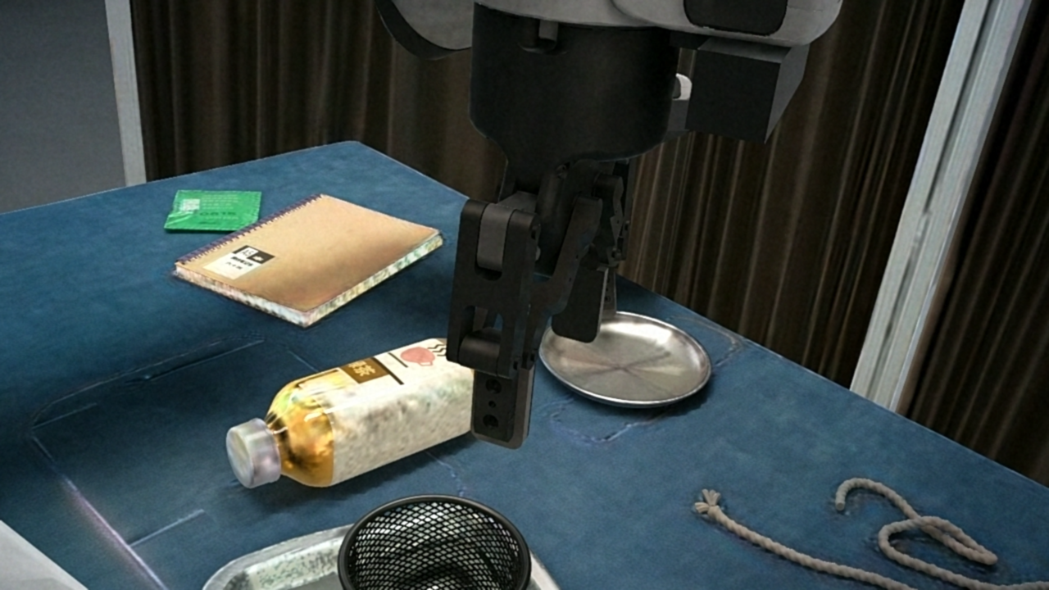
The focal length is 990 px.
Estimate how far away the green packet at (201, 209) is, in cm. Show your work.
Physical size ≈ 8.4 cm
Edge pixels: (170, 209), (258, 211)
Size in the image = √((258 - 170)² + (211 - 209)²) = 88 px
Depth = focal length × physical size / size in the image = 990 × 8.4 / 88 = 94.5 cm
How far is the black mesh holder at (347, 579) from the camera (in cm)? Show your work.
Physical size ≈ 8.5 cm
Edge pixels: (341, 542), (525, 542)
Size in the image = 525 - 341 = 184 px
Depth = focal length × physical size / size in the image = 990 × 8.5 / 184 = 45.7 cm
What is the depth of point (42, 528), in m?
0.58
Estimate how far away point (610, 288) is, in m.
0.81
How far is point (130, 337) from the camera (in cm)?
76.7
